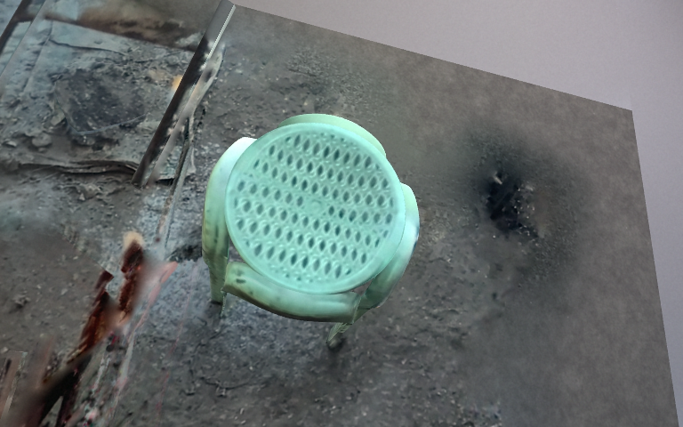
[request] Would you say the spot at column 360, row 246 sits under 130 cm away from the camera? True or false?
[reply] True
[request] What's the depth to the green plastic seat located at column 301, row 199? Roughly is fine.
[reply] 61 cm
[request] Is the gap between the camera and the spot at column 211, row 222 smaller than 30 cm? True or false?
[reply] False
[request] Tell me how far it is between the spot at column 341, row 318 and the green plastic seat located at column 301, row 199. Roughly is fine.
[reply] 18 cm
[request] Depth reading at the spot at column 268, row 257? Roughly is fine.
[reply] 55 cm
